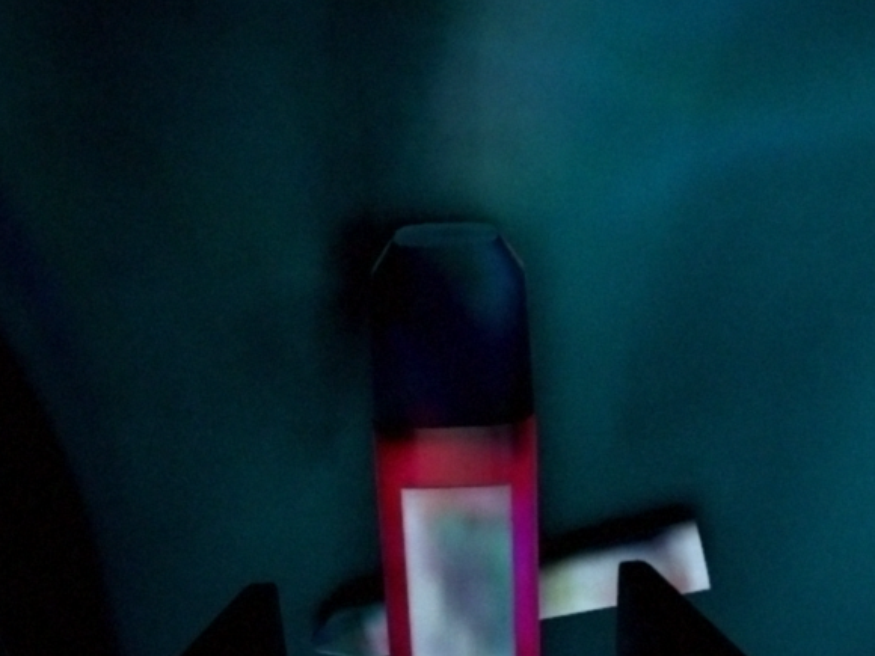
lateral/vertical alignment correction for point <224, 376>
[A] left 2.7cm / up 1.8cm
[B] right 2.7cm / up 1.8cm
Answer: [A] left 2.7cm / up 1.8cm
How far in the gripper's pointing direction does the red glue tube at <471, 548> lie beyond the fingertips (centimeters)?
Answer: 0.9cm
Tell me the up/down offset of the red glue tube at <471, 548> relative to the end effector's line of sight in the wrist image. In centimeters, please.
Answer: Up 0.2cm
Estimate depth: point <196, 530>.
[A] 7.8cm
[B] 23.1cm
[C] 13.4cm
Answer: [C] 13.4cm
